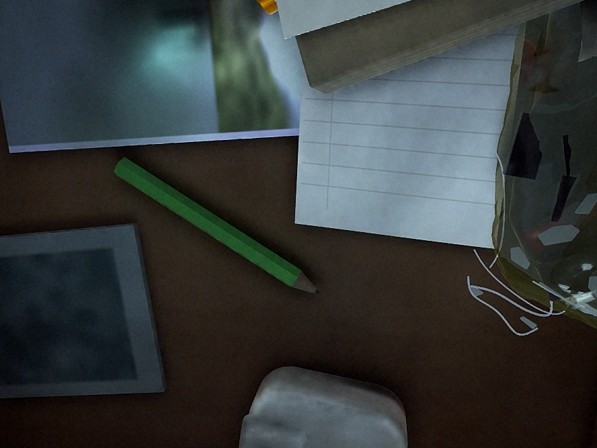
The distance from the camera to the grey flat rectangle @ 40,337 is 24cm.
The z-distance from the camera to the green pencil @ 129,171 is 21cm.
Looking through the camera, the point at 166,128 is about 21cm away.
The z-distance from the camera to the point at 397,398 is 22cm.
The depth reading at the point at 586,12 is 16cm.
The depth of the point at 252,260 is 21cm.
